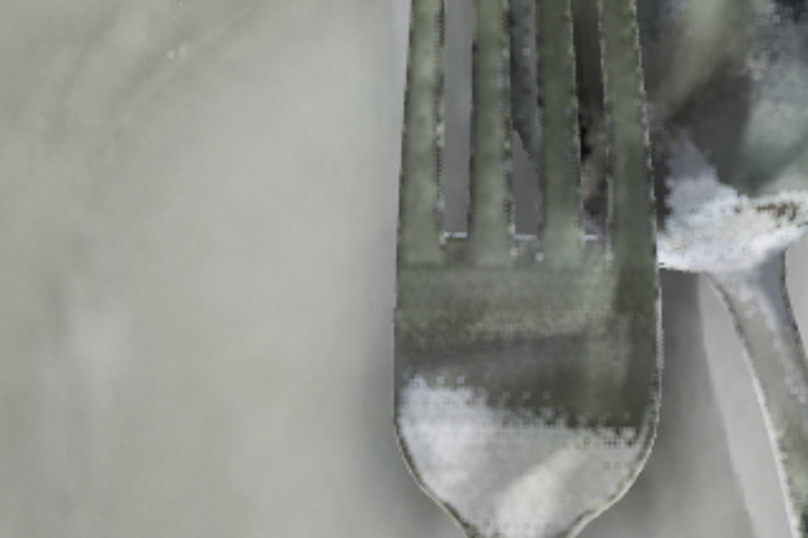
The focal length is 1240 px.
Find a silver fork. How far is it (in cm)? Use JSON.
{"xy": [478, 357], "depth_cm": 12.5}
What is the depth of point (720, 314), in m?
0.131
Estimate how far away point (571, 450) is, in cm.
12.0
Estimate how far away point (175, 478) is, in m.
0.132
